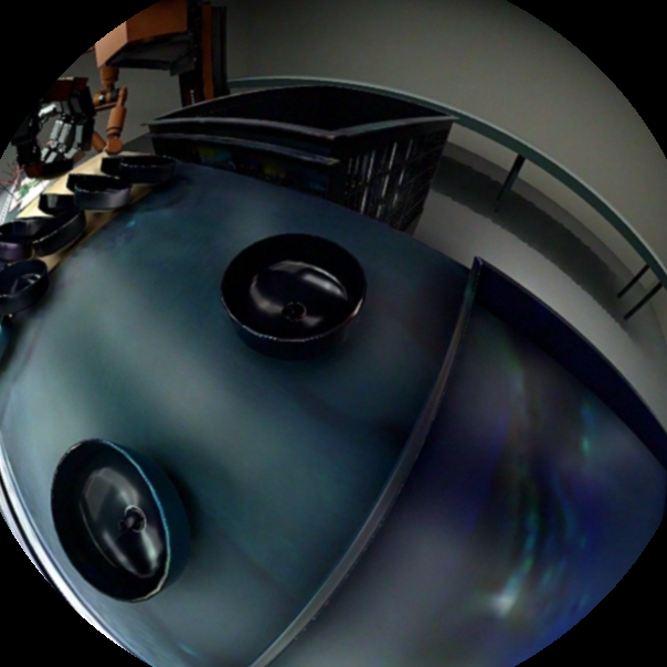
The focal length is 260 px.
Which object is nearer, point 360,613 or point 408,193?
point 360,613

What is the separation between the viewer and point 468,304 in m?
0.131

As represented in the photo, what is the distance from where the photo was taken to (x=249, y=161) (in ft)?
0.857

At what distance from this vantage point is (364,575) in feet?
0.264

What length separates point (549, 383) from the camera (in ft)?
0.466

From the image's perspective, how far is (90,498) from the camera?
73 mm

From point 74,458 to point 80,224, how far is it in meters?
0.247

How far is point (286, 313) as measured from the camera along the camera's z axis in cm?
14.8

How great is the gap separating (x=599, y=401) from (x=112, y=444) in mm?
332

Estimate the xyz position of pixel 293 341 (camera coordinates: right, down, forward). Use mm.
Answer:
(-17, 4, 110)

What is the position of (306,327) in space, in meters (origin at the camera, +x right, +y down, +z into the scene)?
(-0.015, -0.003, 0.146)

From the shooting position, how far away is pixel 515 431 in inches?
4.83

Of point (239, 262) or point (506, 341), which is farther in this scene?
point (506, 341)

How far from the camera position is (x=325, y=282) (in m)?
0.161

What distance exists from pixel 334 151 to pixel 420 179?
0.426 meters

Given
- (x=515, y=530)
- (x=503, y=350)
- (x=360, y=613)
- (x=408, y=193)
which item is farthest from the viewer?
(x=408, y=193)

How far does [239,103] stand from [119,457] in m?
0.685
